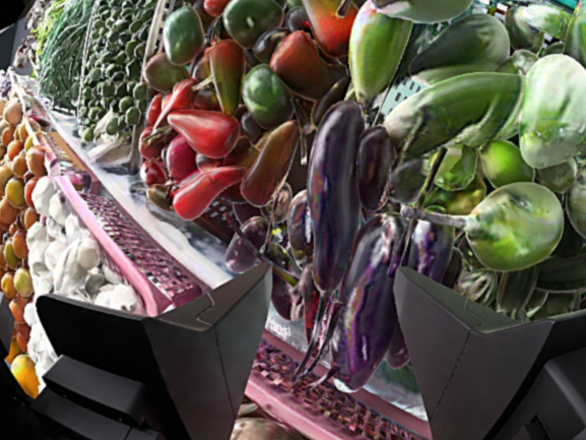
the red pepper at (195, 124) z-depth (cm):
26.0
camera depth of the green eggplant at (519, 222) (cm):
11.9
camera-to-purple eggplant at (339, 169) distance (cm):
18.0
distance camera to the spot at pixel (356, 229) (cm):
19.3
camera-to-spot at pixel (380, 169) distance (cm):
17.6
